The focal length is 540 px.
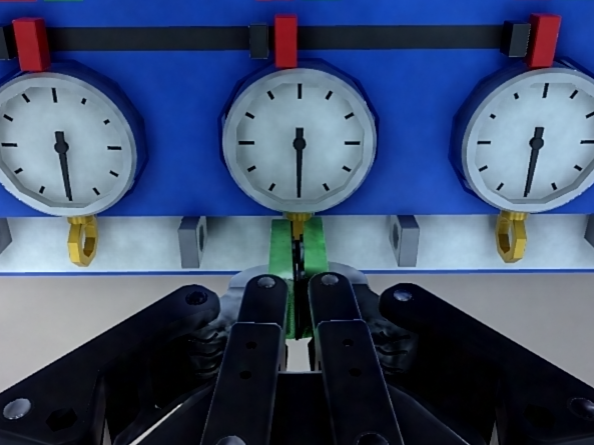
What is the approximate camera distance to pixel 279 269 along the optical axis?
15.9cm

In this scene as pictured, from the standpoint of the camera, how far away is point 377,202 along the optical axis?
178 mm

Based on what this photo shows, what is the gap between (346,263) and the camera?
0.203 metres

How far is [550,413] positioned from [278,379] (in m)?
0.055

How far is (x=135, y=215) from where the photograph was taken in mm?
180

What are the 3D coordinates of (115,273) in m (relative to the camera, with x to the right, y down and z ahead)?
(-0.068, 0.019, 0.204)

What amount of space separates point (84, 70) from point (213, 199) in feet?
0.181

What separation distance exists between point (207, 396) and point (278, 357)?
17mm

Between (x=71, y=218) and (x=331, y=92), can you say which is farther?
(x=71, y=218)

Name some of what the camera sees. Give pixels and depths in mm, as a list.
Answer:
- round white dial (314, 155): 166 mm

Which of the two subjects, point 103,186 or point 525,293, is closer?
point 103,186

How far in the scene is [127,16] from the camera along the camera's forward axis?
150mm

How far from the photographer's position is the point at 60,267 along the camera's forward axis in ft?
0.666

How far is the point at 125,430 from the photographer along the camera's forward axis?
130 mm

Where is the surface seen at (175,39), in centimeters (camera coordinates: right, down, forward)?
(-3.5, -5.3, 15.3)

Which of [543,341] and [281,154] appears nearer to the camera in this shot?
[281,154]

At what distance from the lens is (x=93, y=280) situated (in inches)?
9.62

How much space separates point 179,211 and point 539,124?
4.55 inches
